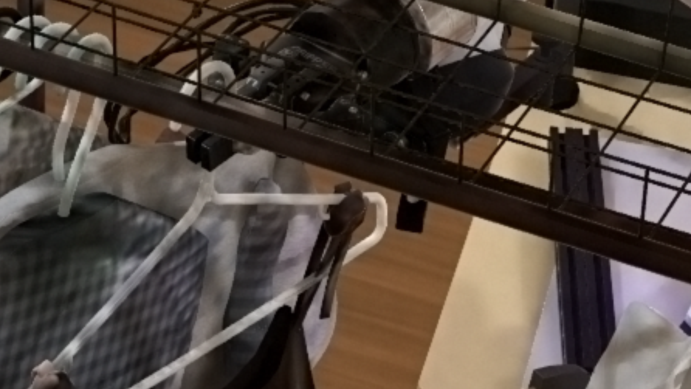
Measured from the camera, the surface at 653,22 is 11.0 ft away.
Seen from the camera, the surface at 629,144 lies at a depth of 10.8 ft.
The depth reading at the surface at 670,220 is 10.4 ft.
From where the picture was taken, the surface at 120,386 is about 7.3 ft away.
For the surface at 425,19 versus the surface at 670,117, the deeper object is the surface at 670,117.
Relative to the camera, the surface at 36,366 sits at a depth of 6.9 ft.
